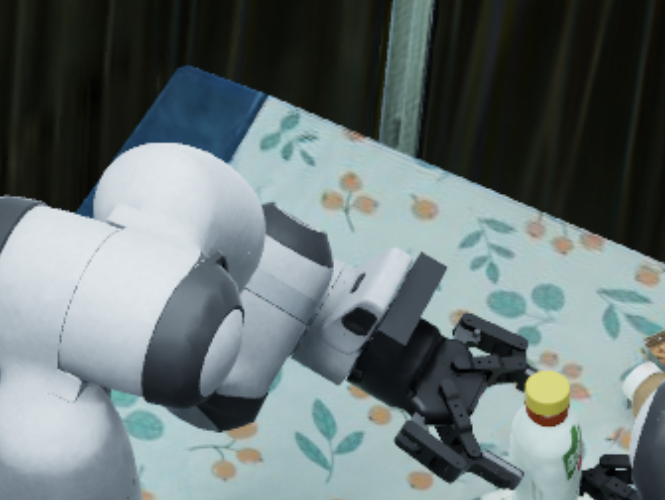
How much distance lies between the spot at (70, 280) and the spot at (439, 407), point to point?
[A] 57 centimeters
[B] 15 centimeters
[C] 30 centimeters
[A] 57 centimeters

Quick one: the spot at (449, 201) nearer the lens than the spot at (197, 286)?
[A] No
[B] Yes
[A] No

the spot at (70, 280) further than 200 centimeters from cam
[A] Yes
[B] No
[A] Yes

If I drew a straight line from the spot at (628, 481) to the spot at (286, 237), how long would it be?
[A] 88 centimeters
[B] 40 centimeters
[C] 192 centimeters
[B] 40 centimeters

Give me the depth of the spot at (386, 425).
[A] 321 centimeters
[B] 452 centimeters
[B] 452 centimeters

